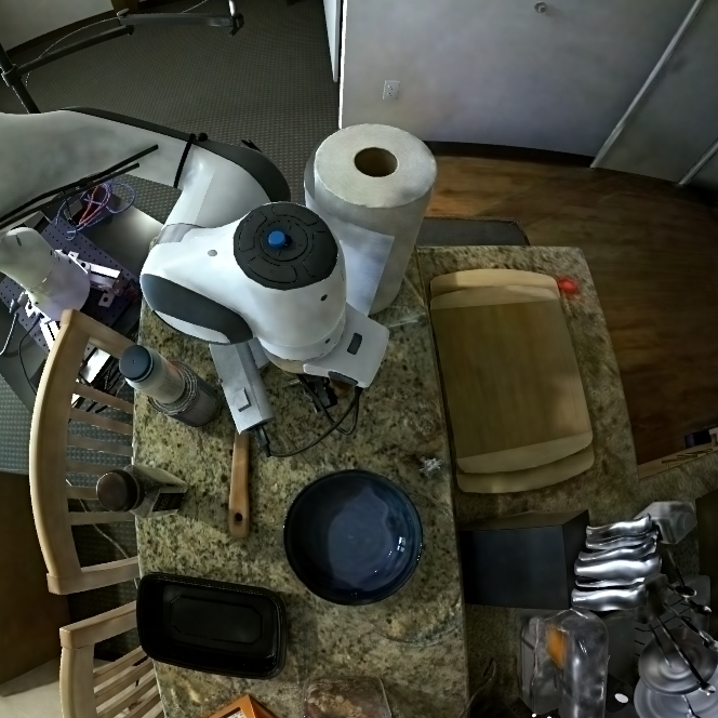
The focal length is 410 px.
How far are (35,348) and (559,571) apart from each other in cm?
121.3

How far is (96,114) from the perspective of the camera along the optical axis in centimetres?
26.6

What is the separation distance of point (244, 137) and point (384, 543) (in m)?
2.185

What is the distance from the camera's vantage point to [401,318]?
0.671 meters

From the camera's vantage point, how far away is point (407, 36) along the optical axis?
4.315ft

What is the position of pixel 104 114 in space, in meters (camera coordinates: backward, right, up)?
(-0.270, -0.228, 0.217)

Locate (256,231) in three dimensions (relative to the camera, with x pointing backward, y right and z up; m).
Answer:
(-0.263, -0.069, 0.086)

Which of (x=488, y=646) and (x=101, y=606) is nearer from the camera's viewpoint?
(x=488, y=646)

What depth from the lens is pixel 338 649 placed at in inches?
20.00

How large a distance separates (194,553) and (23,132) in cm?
57.4

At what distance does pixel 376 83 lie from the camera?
1.560 m

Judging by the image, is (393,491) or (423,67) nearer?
(393,491)

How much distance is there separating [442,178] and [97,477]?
85.60 inches

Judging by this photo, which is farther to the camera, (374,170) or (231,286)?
(374,170)

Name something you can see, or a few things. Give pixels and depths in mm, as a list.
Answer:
- wooden cutting board (497,391): 727 mm
- black tray (235,623): 505 mm
- bottle (156,502): 460 mm
- wooden spoon (239,484): 559 mm
- wooden chair (112,343): 669 mm
- dark blue bowl (354,560): 544 mm

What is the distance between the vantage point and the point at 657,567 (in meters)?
0.374

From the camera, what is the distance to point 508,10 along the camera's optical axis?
1166 mm

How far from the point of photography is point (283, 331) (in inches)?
11.88
